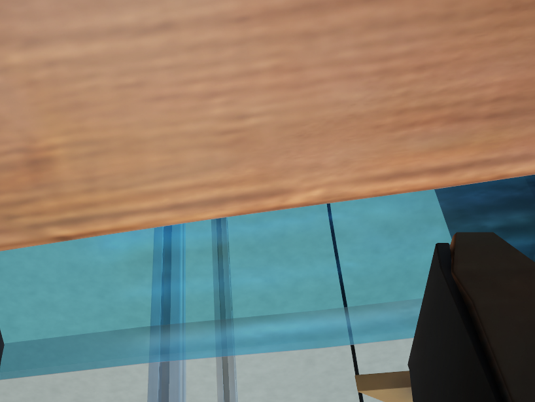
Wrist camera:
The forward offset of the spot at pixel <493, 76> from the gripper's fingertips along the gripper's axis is 8.3 centimeters.
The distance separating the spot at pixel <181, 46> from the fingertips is 8.3 centimeters.
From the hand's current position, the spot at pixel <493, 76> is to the right.
